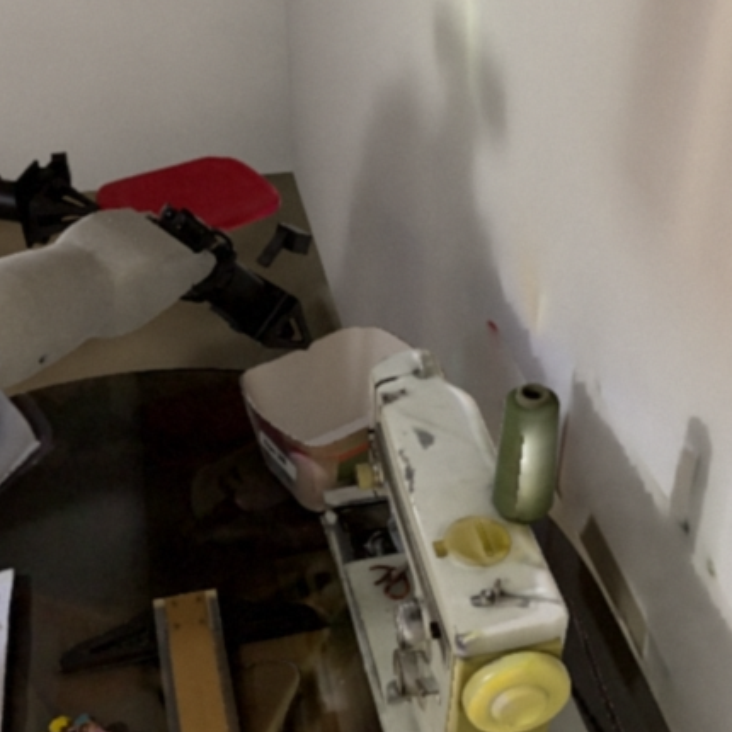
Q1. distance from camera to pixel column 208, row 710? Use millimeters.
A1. approx. 1056 millimeters

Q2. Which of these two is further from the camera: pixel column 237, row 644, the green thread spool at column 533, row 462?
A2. pixel column 237, row 644

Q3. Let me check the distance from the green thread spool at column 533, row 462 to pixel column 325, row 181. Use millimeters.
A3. approx. 2135 millimeters

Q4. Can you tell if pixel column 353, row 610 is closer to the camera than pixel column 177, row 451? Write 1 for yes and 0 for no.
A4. 1

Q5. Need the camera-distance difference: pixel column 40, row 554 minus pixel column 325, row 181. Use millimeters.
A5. approx. -1658 millimeters

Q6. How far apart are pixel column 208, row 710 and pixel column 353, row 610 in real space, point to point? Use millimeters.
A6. approx. 168 millimeters

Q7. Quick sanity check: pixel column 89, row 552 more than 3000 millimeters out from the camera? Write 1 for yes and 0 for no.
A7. 0

